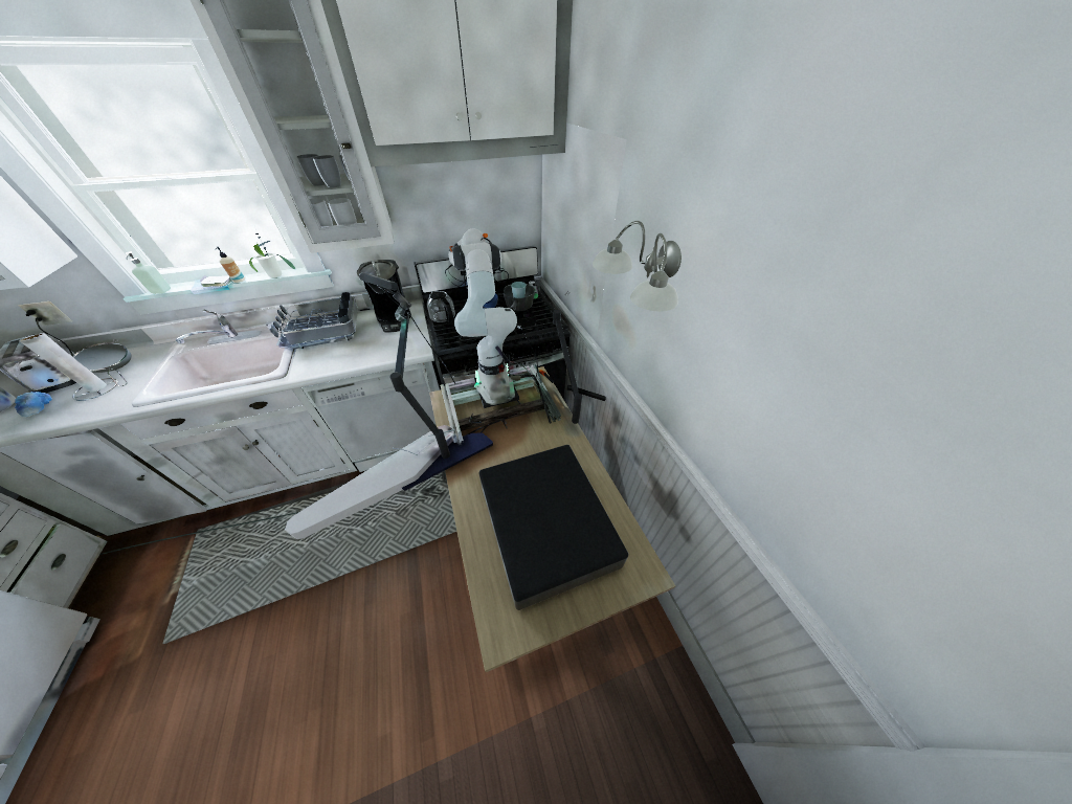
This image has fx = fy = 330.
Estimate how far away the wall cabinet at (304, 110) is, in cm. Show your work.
True span ~ 30.9 cm
Edges: (262, 131), (336, 96)
Span in the image = sqrt((336 - 262)**2 + (131 - 96)**2) = 82 px
Distance = focal length * true span / span in the image = 330 * 30.9 / 82 = 124.4 cm
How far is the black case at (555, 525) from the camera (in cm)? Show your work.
True span ~ 45.1 cm
Edges: (534, 454), (574, 588)
Span in the image = sqrt((574 - 534)**2 + (588 - 454)**2) = 140 px
Distance = focal length * true span / span in the image = 330 * 45.1 / 140 = 106.3 cm
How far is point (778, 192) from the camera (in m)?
0.743
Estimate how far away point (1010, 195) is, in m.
0.459
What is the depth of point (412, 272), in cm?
207.7
